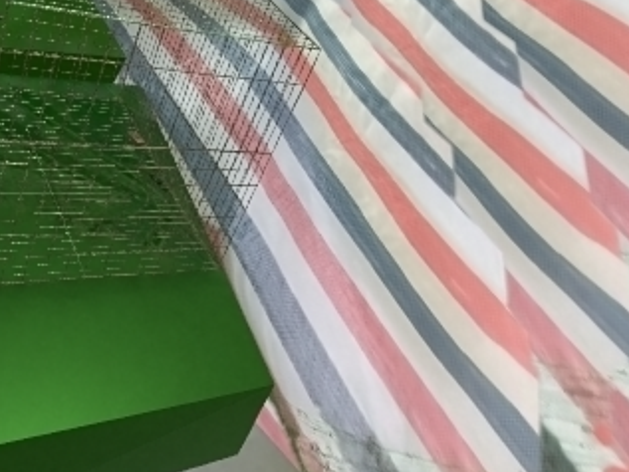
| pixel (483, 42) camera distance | 108 cm |
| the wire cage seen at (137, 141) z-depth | 99 cm |
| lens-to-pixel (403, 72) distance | 120 cm |
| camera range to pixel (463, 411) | 114 cm |
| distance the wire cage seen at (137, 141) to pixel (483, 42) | 62 cm |
